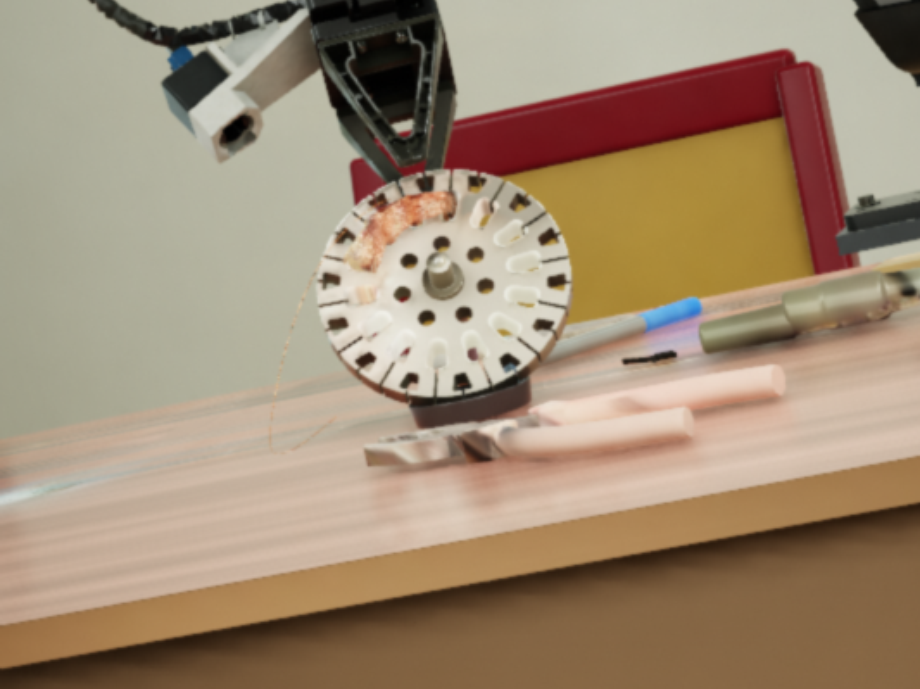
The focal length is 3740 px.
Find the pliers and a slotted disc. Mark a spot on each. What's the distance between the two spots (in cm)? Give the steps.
Pliers: pixel (622, 408), depth ≈ 168.8 cm
Slotted disc: pixel (375, 246), depth ≈ 187.7 cm
Gap in the image plane ≈ 14.5 cm
Depth gap = 187.7 - 168.8 = 18.9 cm
Distance = √(gap in the image plane² + depth gap²) = √(14.5² + 18.9²) = 23.8 cm
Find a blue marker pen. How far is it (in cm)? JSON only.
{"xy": [596, 342], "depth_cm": 200.8}
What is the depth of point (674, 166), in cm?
278.1
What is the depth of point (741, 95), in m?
2.758
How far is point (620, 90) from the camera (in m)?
2.782
